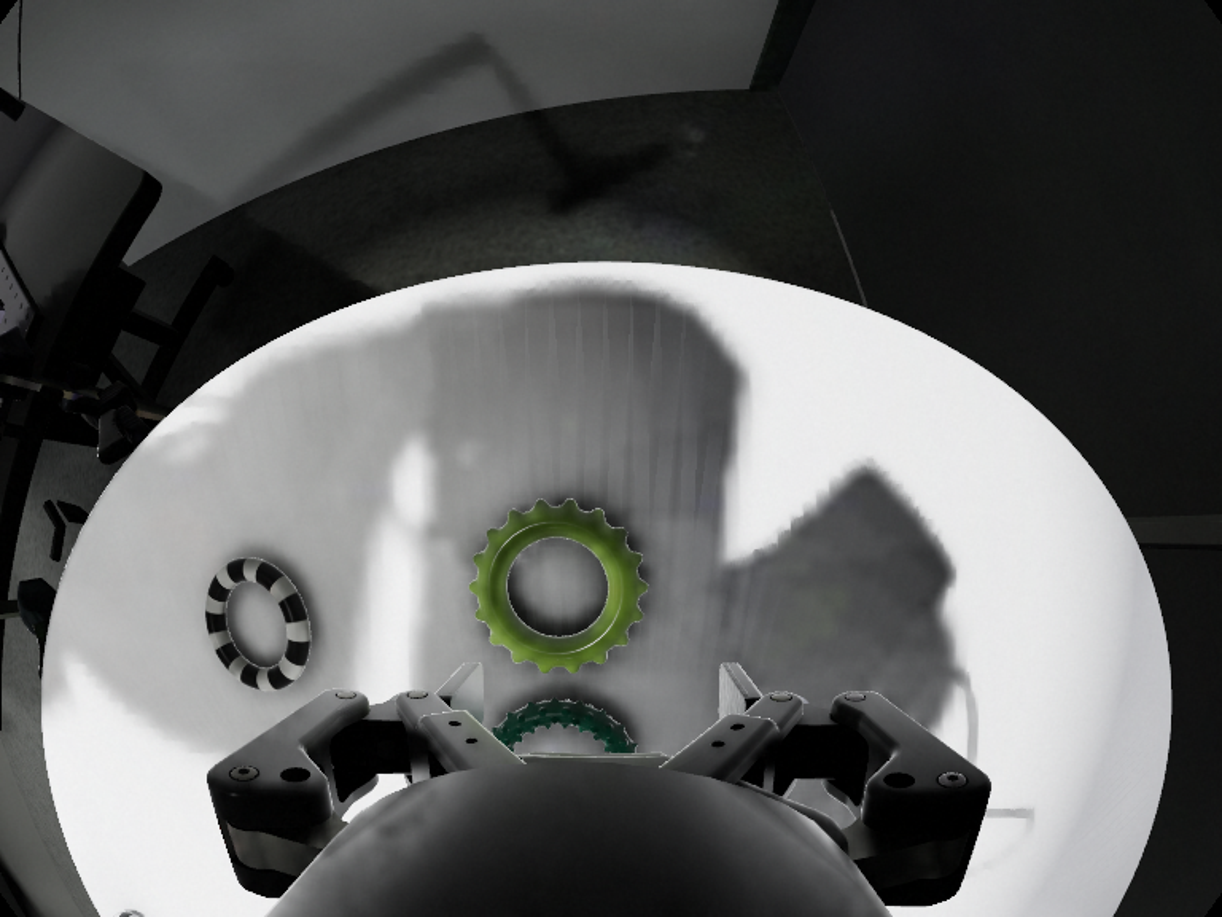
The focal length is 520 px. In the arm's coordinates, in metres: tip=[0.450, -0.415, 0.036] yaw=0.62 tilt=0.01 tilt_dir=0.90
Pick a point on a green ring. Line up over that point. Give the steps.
Green ring: at (549, 717)
Where the gripper would land: (602, 669)
Gap right in the picture ≈ -0.019 m
Gap up in the picture ≈ -0.017 m
Picture right, in the arm's axes = (cos(yaw), sin(yaw)) = (cos(0.62), sin(0.62)) = (0.814, 0.581)
Picture up, in the arm's axes = (-sin(yaw), cos(yaw)) = (-0.581, 0.814)
Move = gap right × picture right + gap up × picture up = -0.019 × (0.814, 0.581) + (-0.017) × (-0.581, 0.814) = (-0.006, -0.025) m
Target = tip + move = (0.450, -0.415) + (-0.006, -0.025) = (0.444, -0.440) m
Length of the move = √((-0.006)² + (-0.025)²) = 0.026 m
Lined up already (within 0.02 m)? 0.026 ≥ 0.02, so no
